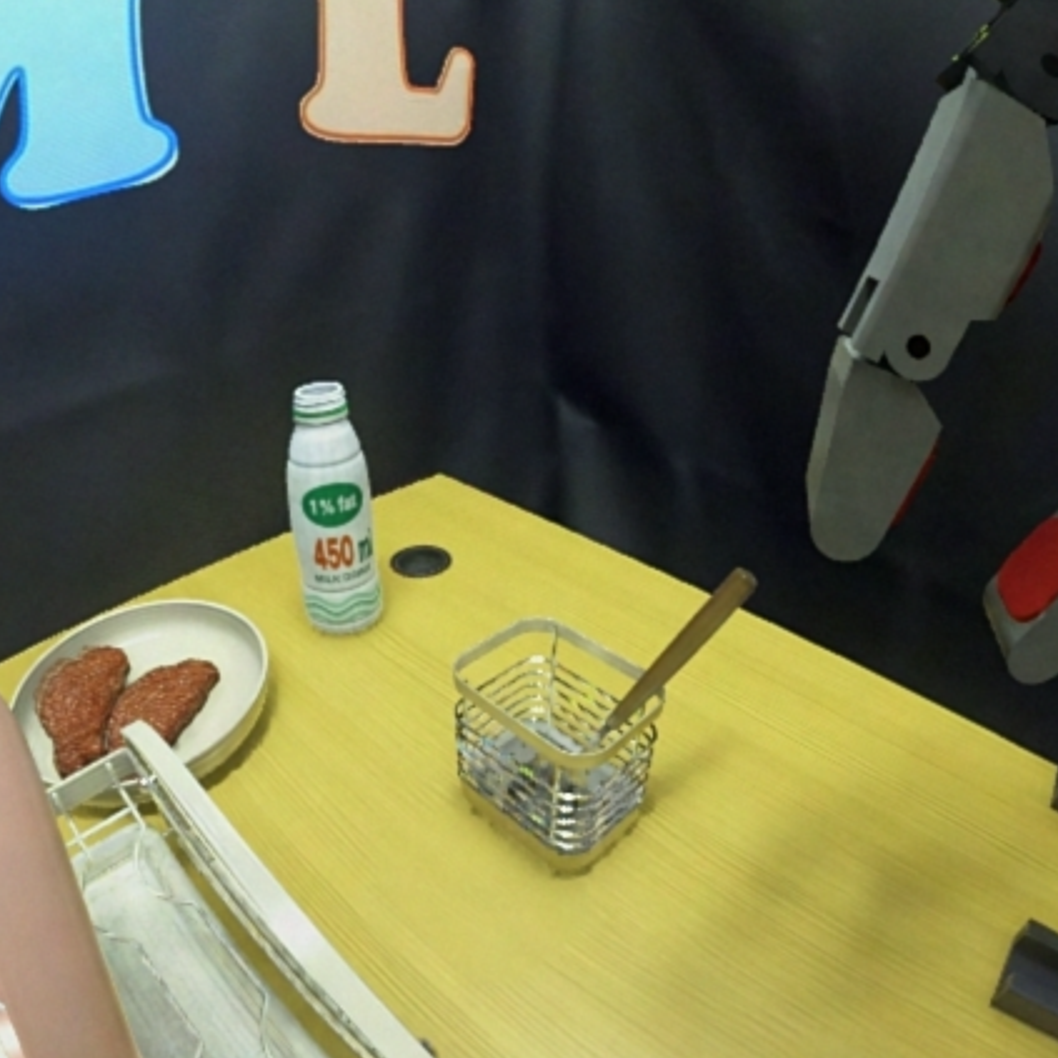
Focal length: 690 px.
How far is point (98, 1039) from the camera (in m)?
0.115
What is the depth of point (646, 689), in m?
0.348
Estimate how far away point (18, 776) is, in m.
0.138
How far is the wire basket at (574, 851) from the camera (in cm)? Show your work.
Real size ≈ 13.2 cm
Edge pixels: (458, 657), (640, 803)
Size in pixels = √((640 − 458)² + (803 − 657)²) = 233 px
Depth = focal length × real size / size in pixels = 690 × 13.2 / 233 = 39.1 cm
